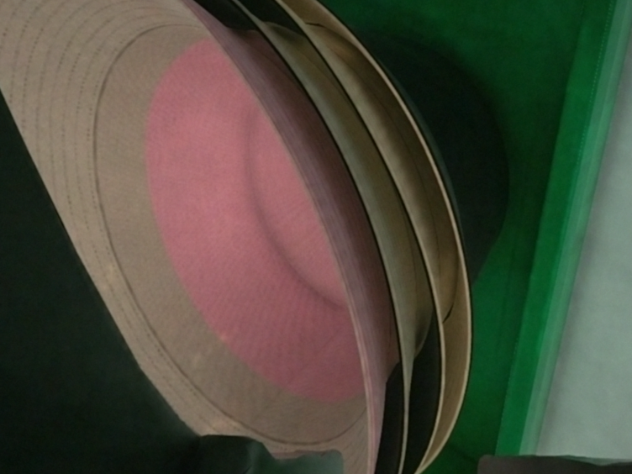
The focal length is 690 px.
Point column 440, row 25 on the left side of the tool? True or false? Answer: false
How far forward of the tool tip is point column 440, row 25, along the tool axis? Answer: Point column 440, row 25: 26.8 centimetres.
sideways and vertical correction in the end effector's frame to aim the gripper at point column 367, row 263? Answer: You'd move 0.8 centimetres left and 2.2 centimetres down.
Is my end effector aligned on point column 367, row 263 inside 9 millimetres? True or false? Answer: false
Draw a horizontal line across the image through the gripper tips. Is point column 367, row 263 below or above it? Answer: In the image, point column 367, row 263 is above the gripper tips.
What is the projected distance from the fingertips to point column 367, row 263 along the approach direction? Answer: 9.8 centimetres forward.
